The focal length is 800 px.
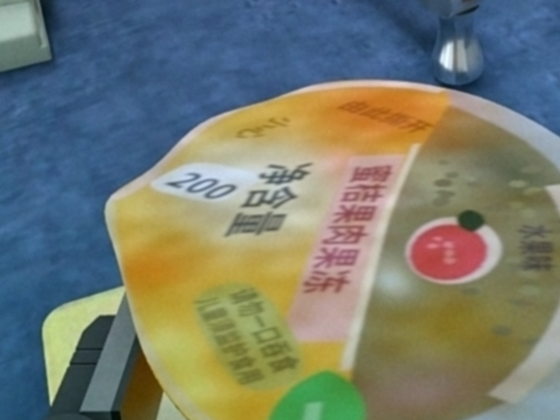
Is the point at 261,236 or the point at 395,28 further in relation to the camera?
the point at 395,28

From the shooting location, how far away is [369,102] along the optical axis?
0.597 ft

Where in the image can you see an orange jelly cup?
(421, 363)

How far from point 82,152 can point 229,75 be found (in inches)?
2.74

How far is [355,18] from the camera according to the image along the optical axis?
1.183ft

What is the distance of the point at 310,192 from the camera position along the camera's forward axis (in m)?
0.162

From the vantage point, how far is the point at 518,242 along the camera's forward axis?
15.1cm

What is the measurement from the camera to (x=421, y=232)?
0.154 meters

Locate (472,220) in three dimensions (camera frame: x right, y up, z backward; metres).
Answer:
(0.038, -0.002, -0.155)

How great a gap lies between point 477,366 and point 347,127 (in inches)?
2.54

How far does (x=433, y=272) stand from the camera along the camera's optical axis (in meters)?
0.147

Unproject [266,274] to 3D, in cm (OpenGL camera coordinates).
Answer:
(-0.2, -1.2, -14.8)

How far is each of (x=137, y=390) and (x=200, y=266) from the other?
2.4 centimetres

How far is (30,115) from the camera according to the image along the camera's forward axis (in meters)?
0.330

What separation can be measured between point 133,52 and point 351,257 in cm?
23.4

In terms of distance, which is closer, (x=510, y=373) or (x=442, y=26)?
(x=510, y=373)

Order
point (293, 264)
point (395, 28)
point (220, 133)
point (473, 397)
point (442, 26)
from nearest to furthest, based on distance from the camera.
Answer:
point (473, 397)
point (293, 264)
point (220, 133)
point (442, 26)
point (395, 28)

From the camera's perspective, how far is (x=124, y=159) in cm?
30.7
